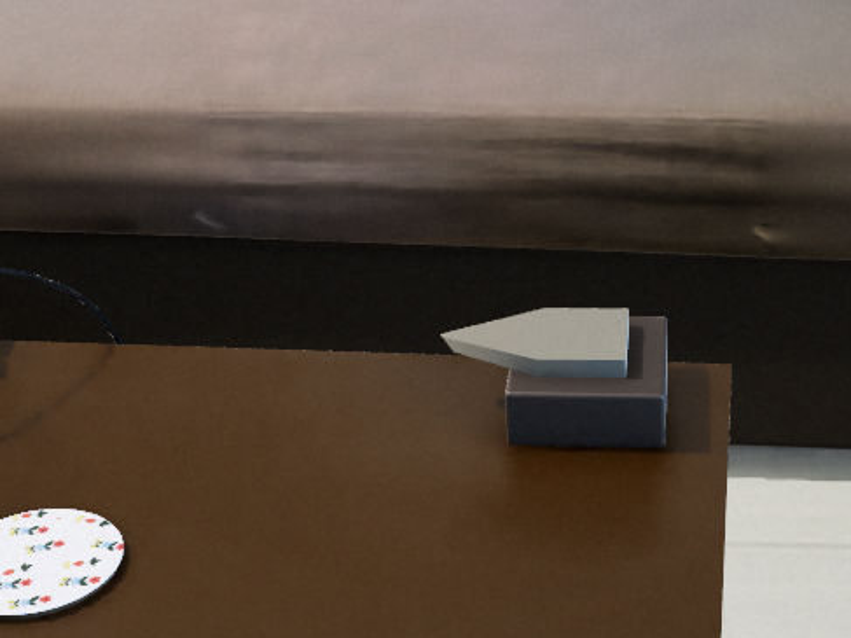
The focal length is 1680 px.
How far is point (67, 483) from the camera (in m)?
1.035
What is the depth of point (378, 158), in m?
1.514
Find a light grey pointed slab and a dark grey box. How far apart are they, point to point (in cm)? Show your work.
Light grey pointed slab: at (539, 338), depth ≈ 106.4 cm
Dark grey box: at (617, 402), depth ≈ 103.2 cm
Offset across the image ≈ 6.4 cm
Depth offset = 106.4 - 103.2 = 3.2 cm
Total distance = √(offset across the image² + depth offset²) = √(6.4² + 3.2²) = 7.2 cm
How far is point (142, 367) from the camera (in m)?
1.148
